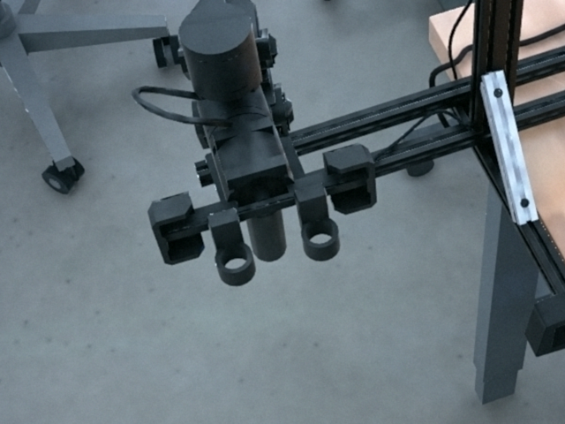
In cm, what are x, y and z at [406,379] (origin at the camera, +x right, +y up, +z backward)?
(21.6, -29.1, -189.4)

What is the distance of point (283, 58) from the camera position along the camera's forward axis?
7.692 feet

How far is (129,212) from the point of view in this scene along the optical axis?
7.083ft

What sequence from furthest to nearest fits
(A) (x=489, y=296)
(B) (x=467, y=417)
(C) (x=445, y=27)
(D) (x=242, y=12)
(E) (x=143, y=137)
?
(E) (x=143, y=137)
(B) (x=467, y=417)
(A) (x=489, y=296)
(C) (x=445, y=27)
(D) (x=242, y=12)

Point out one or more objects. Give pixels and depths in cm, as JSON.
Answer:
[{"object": "chair", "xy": [11, 21], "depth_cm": 221.6}]

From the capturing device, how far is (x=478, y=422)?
1.836 meters

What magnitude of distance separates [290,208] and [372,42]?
45.8cm

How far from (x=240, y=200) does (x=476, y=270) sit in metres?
1.200

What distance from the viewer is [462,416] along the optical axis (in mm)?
1845

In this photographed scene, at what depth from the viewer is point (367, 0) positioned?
7.925 feet

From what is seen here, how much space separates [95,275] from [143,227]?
0.134 meters

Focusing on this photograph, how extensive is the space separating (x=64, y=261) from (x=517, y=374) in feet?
2.885

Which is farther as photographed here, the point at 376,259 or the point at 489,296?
the point at 376,259

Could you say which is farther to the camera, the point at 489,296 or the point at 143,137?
the point at 143,137

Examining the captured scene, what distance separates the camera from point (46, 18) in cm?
226.3

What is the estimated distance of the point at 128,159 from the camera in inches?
87.96

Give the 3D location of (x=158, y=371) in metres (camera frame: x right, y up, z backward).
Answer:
(-0.222, -0.286, -1.955)

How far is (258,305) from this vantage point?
200.9 centimetres
